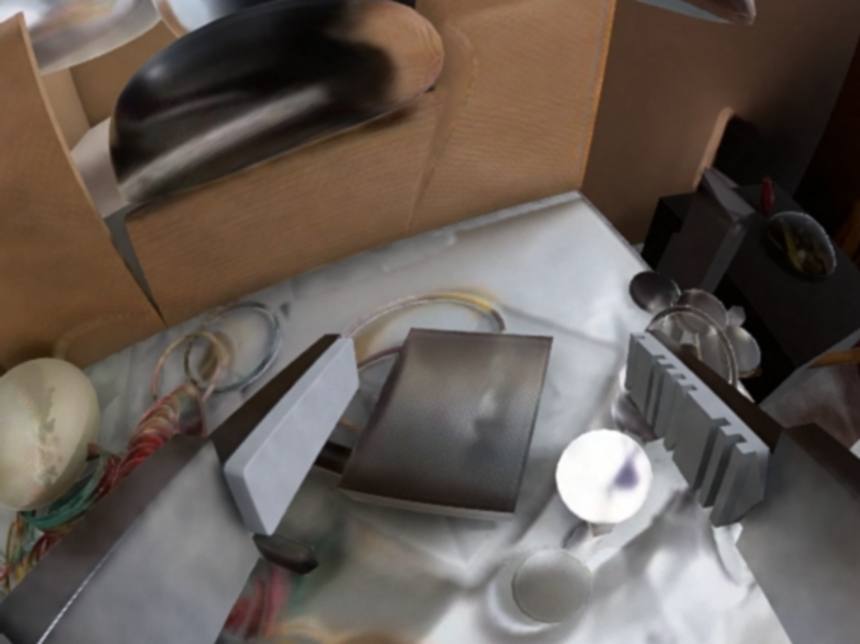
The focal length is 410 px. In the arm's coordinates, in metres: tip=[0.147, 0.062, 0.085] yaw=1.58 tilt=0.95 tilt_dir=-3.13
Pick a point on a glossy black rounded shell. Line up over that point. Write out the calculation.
Glossy black rounded shell: at (253, 73)
Going straight down, the gripper lands at: (493, 387)
Offset right in the picture ≈ -0.051 m
Offset up in the picture ≈ 0.040 m
Picture right, in the arm's axes = (cos(yaw), sin(yaw)) = (cos(1.58), sin(1.58)) = (-0.009, 1.000)
Picture up, in the arm's axes = (-sin(yaw), cos(yaw)) = (-1.000, -0.009)
Move = offset right × picture right + offset up × picture up = -0.051 × (-0.009, 1.000) + 0.040 × (-1.000, -0.009) = (-0.040, -0.051) m
Goal = tip + move = (0.147, 0.062) + (-0.040, -0.051) = (0.107, 0.011) m
Distance to move = √((-0.040)² + (-0.051)²) = 0.065 m
Lined up to begin with (within 0.02 m)? 0.065 ≥ 0.02, so no
